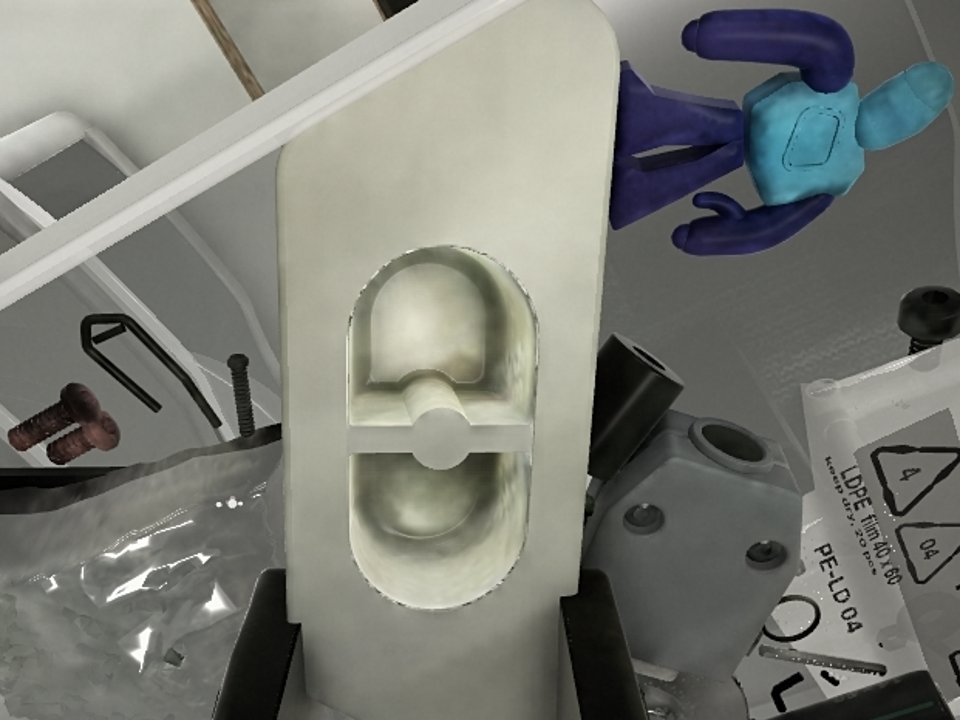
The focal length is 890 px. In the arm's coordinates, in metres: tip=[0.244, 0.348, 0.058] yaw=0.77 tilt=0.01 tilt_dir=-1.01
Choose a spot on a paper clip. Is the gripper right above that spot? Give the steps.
Paper clip: at (85, 336)
Going straight down, the gripper lands at: (438, 527)
Offset right in the image ≈ -0.048 m
Offset up in the image ≈ 0.033 m
Image right, in the arm's axes = (cos(yaw), sin(yaw)) = (cos(0.77), sin(0.77)) = (0.718, 0.696)
Image up, in the arm's axes = (-sin(yaw), cos(yaw)) = (-0.696, 0.718)
Move = offset right × image right + offset up × image up = -0.048 × (0.718, 0.696) + 0.033 × (-0.696, 0.718) = (-0.057, -0.010) m
Target = tip + move = (0.244, 0.348) + (-0.057, -0.010) = (0.187, 0.338) m
Length of the move = √((-0.057)² + (-0.010)²) = 0.058 m
Lined up (within 0.02 m)? 0.058 ≥ 0.02, so no
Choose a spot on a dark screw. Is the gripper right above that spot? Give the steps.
Dark screw: at (915, 315)
Going straight down, the gripper lands at: (438, 527)
Offset right in the image ≈ 0.064 m
Offset up in the image ≈ 0.036 m
Image right, in the arm's axes = (cos(yaw), sin(yaw)) = (cos(0.77), sin(0.77)) = (0.718, 0.696)
Image up, in the arm's axes = (-sin(yaw), cos(yaw)) = (-0.696, 0.718)
Move = offset right × image right + offset up × image up = 0.064 × (0.718, 0.696) + 0.036 × (-0.696, 0.718) = (0.021, 0.070) m
Target = tip + move = (0.244, 0.348) + (0.021, 0.070) = (0.265, 0.418) m
Length of the move = √(0.021² + 0.070²) = 0.073 m
Lined up (within 0.02 m)? 0.073 ≥ 0.02, so no
